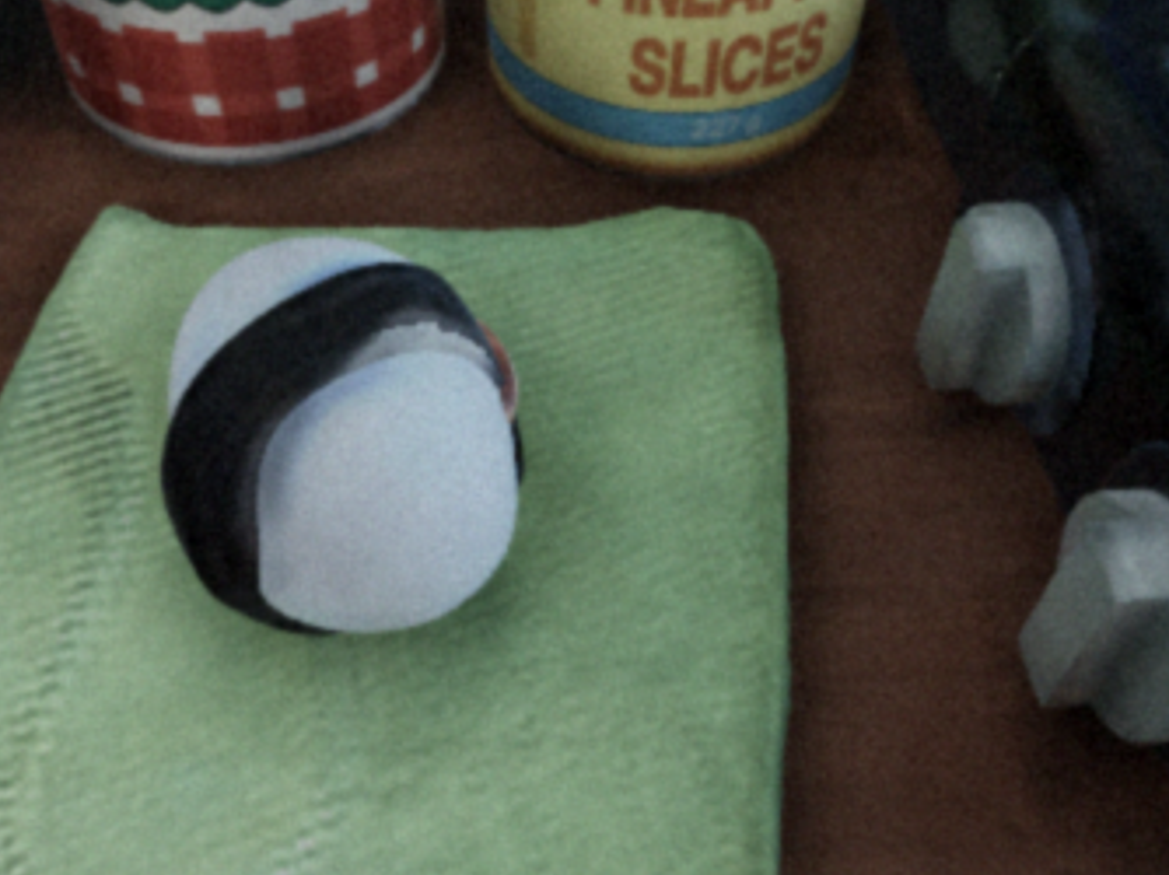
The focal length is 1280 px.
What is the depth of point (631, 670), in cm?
14.7
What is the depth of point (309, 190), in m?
0.212
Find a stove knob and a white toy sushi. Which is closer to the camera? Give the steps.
Stove knob: pixel (988, 309), depth ≈ 17.1 cm
White toy sushi: pixel (320, 456), depth ≈ 13.0 cm
Comparison: 13.0 < 17.1
Answer: white toy sushi
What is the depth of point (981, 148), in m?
0.195
